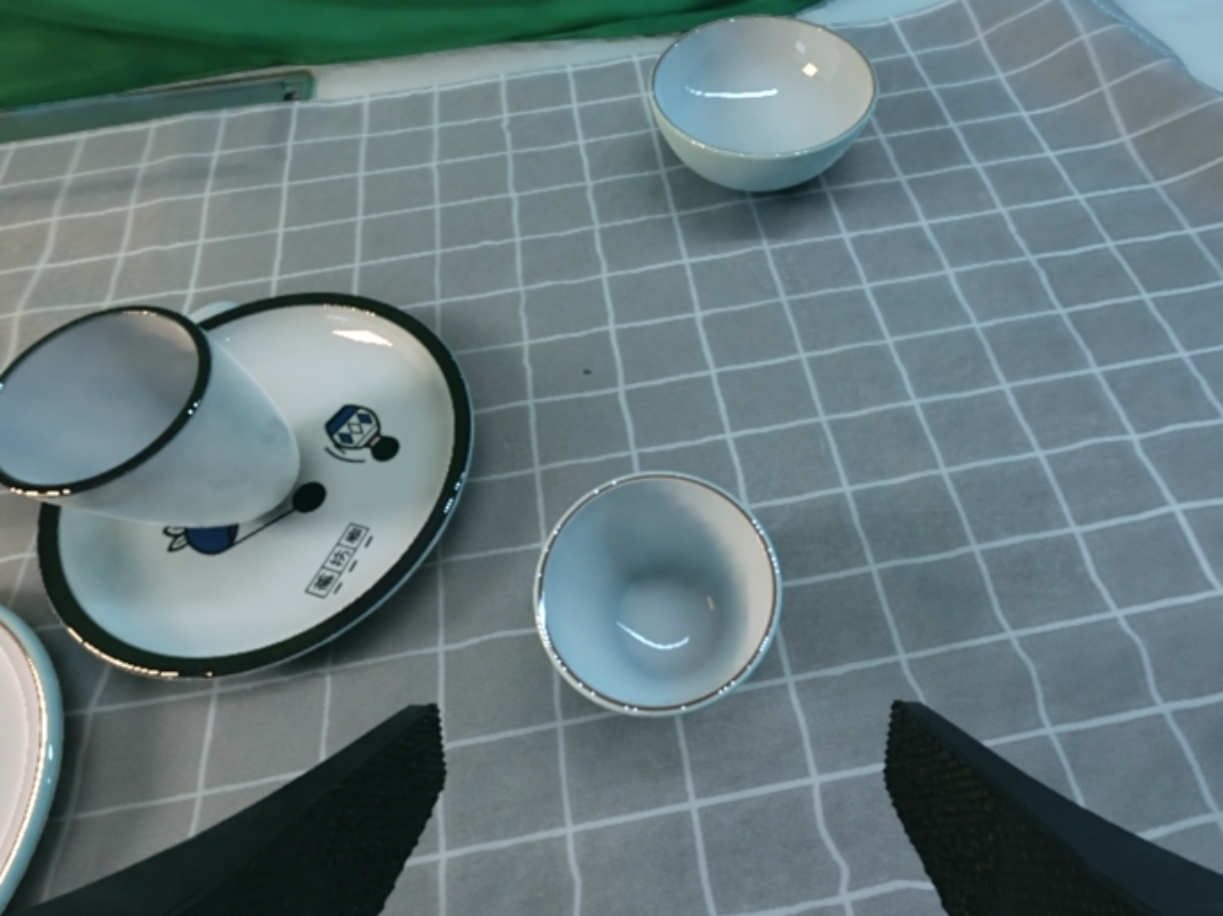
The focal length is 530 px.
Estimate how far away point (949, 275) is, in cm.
29.3
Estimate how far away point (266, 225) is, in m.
0.324
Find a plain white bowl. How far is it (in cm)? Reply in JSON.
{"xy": [777, 89], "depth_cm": 33.4}
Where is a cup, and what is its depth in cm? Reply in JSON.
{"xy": [649, 558], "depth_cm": 21.9}
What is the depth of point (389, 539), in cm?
23.6
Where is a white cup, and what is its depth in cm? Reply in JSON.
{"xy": [110, 374], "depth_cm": 20.6}
